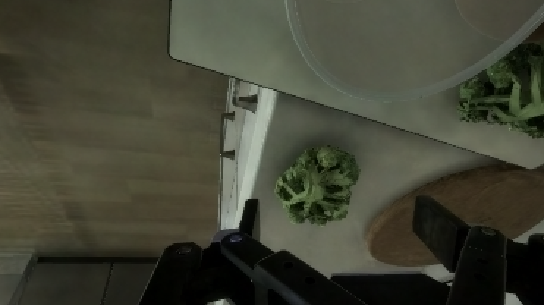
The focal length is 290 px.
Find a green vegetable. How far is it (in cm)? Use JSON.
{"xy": [336, 172], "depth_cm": 19.3}
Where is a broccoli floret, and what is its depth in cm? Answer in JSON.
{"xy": [512, 104], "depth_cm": 15.4}
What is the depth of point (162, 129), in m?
1.377
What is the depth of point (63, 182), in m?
1.575
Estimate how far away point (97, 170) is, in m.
1.535
